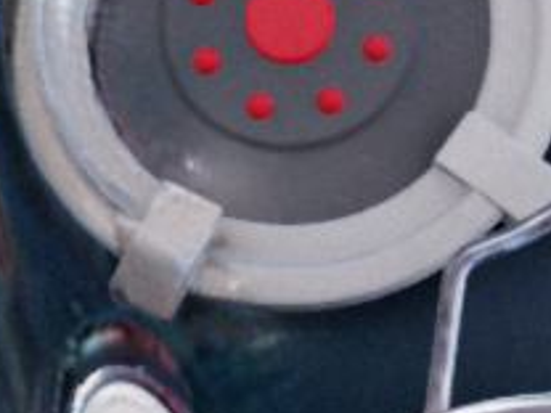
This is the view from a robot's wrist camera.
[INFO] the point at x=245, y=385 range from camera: 0.23 meters.
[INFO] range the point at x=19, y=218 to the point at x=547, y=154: 0.08 meters.
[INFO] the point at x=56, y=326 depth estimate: 0.23 meters.
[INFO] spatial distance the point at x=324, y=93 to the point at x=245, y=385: 0.04 meters.
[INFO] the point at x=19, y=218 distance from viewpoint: 0.23 meters.
